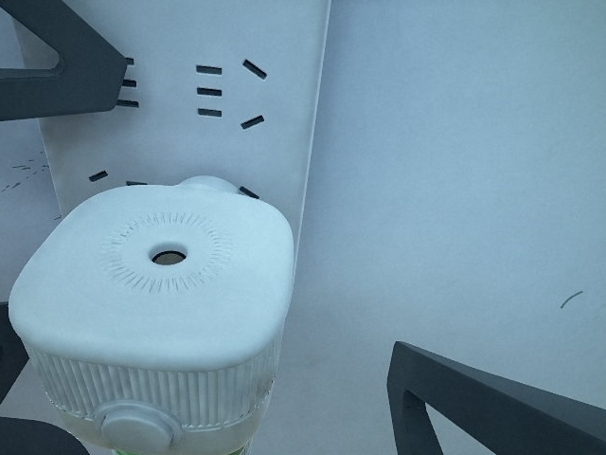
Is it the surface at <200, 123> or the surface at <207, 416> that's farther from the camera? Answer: It's the surface at <200, 123>.
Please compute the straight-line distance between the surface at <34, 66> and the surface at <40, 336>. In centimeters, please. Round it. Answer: Straight line: 9 cm.
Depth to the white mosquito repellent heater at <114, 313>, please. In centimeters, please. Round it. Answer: The camera is 8 cm from the white mosquito repellent heater at <114, 313>.
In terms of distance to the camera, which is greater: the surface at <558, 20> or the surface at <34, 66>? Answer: The surface at <558, 20>, by depth.
